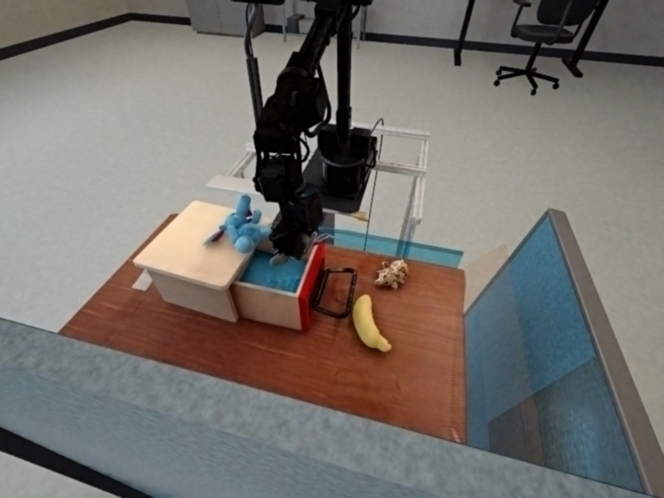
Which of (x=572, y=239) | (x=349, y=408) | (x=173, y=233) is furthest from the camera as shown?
(x=572, y=239)

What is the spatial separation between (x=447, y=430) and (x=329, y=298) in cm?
24.9

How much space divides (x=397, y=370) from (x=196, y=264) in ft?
1.05

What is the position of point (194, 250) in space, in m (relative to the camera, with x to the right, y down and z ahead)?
(-0.202, 0.002, 0.481)

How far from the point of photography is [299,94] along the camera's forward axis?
33.6 cm

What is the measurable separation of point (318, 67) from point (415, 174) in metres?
0.50

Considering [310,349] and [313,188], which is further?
[310,349]

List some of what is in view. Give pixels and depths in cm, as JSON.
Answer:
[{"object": "grey plush toy", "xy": [309, 240], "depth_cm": 44.3}, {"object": "yellow banana", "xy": [365, 322], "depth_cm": 48.4}, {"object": "spotted leopard plush", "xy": [394, 275], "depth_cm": 55.8}, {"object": "blue elephant plush", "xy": [244, 230], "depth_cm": 46.8}]

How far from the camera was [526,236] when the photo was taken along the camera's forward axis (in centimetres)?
65.3

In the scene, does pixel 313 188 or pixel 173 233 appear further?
pixel 173 233

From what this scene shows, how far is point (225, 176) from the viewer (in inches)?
31.39

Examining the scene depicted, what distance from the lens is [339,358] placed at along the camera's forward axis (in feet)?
1.56

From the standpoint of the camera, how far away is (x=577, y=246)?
0.54 metres

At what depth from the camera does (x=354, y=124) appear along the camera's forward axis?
1.02 m

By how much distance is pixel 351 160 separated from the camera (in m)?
0.67

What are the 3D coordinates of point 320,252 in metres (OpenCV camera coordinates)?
(-0.018, 0.006, 0.505)

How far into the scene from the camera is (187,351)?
1.567 feet

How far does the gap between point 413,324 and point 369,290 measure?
93mm
